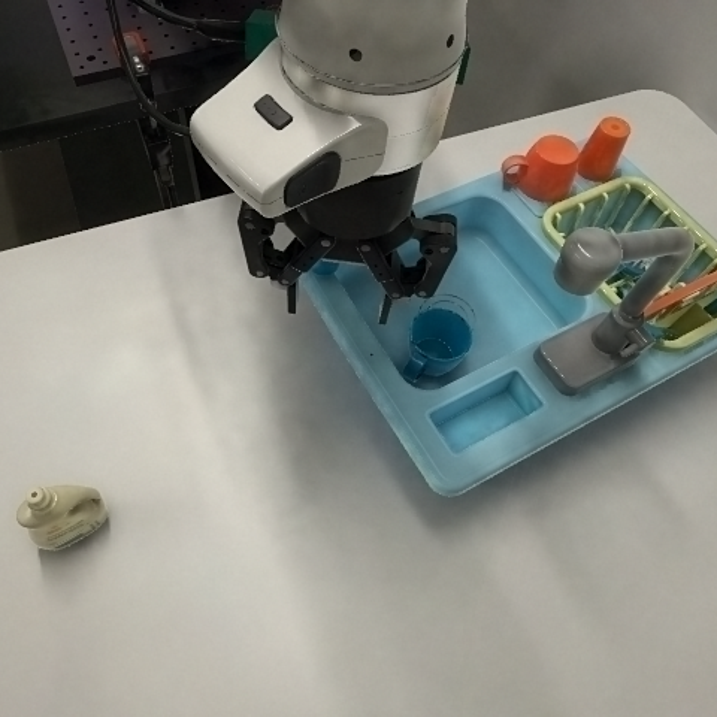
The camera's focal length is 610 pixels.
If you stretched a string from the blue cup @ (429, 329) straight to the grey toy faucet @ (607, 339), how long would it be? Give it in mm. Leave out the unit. 160
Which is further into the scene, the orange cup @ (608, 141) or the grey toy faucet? orange cup
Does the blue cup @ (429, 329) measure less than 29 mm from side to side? no
